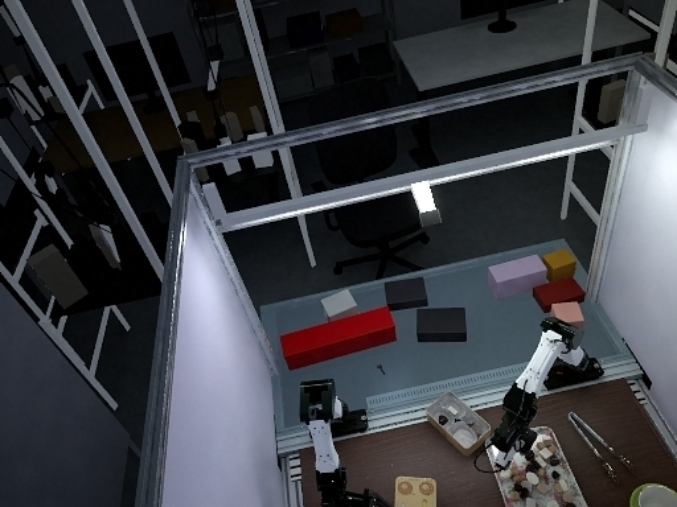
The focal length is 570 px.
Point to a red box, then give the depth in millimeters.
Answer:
(296, 349), 2068 millimeters

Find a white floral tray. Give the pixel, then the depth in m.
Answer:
(579, 498), 1.622 m

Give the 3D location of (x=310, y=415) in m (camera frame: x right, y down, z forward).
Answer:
(-0.077, 0.440, 1.538)

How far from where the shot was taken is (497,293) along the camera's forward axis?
85.63 inches

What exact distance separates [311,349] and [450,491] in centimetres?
67.2

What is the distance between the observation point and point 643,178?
5.366ft

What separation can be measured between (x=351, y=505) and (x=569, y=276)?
1.224 metres

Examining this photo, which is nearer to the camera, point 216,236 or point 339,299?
point 216,236

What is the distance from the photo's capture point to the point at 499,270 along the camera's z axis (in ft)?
7.132

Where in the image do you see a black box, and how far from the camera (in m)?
(426, 328), 2.083 m

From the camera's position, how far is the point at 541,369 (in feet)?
4.936

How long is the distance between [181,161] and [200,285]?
33.4 centimetres

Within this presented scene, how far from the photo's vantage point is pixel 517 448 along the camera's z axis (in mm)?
1579

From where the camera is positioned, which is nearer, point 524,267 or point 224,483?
point 224,483

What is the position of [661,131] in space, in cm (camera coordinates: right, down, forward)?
(85.6, -32.4, 149.8)

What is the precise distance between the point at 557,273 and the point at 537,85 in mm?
907

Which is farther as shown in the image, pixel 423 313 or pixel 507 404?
pixel 423 313

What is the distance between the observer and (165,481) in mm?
947

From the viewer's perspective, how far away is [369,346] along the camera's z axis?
6.963 ft

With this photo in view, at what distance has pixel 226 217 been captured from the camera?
150.7 centimetres

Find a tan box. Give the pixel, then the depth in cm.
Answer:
(451, 439), 179.3 cm
